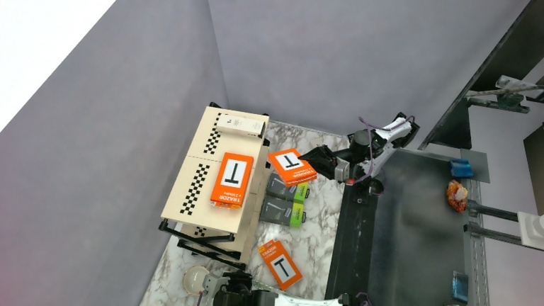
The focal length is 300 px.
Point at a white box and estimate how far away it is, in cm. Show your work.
Location: (259, 126)
Edge pixels: (217, 122), (264, 130)
Size in the image = √((264 - 217)² + (130 - 122)²) = 48 px
Physical size ≈ 17.3 cm
Distance from the camera = focal length · physical size / size in the image = 300 · 17.3 / 48 = 108.1 cm
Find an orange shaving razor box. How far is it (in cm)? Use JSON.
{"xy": [286, 160], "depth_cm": 99.6}
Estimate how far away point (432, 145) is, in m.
2.488
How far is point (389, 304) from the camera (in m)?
1.206
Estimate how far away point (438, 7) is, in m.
0.990
